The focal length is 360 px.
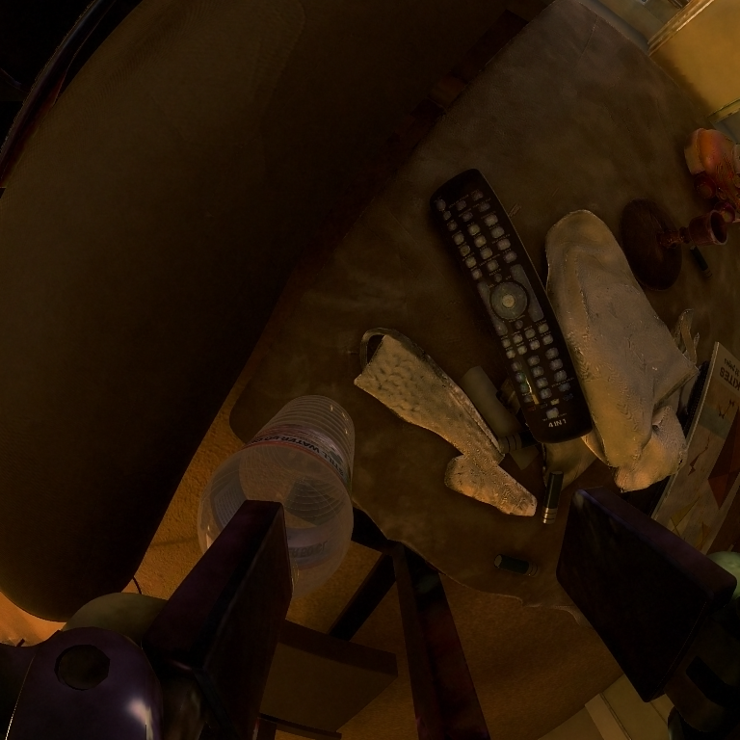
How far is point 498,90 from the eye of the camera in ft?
0.818

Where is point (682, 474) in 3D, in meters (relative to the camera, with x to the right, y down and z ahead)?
(0.284, 0.095, 0.233)

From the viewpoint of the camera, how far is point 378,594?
31.58 inches

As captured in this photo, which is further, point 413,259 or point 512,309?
point 413,259

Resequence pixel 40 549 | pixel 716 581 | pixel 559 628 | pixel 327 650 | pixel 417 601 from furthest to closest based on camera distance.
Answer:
pixel 559 628, pixel 327 650, pixel 417 601, pixel 40 549, pixel 716 581

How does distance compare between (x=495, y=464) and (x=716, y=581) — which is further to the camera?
(x=495, y=464)

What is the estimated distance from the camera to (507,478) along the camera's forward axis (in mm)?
278

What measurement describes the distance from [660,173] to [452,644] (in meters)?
0.703

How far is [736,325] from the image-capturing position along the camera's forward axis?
279mm

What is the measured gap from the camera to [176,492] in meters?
0.882

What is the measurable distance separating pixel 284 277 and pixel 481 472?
21.3cm

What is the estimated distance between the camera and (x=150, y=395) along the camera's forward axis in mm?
172

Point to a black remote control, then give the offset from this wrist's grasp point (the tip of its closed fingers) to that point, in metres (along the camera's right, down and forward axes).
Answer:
(517, 318), offset (0.089, -0.068, 0.167)

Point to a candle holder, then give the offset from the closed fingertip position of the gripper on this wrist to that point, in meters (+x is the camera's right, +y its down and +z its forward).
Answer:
[661, 258], offset (0.264, -0.138, 0.191)

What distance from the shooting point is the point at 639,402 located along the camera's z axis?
198mm

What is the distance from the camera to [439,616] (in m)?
0.523

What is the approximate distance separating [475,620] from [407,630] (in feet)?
2.115

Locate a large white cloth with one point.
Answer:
[640, 445]

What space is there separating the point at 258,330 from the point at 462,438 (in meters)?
0.175

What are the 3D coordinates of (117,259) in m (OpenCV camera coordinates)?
(-0.118, -0.052, 0.135)
